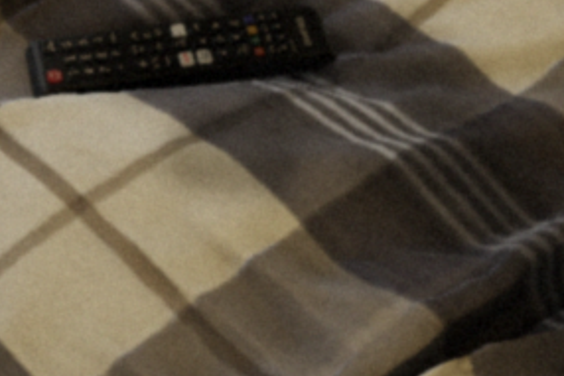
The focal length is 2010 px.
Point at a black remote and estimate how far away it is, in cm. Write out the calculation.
Position in the image: (182, 48)
Edge pixels: (27, 74), (329, 36)
Apparent span = √((329 - 27)² + (74 - 36)²) = 304 px
Physical span ≈ 16.9 cm
Distance = focal length × physical span / apparent span = 2010 × 16.9 / 304 = 111.7 cm
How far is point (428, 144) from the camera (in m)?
1.058
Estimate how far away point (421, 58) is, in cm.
112.0
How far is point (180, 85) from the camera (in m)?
1.109
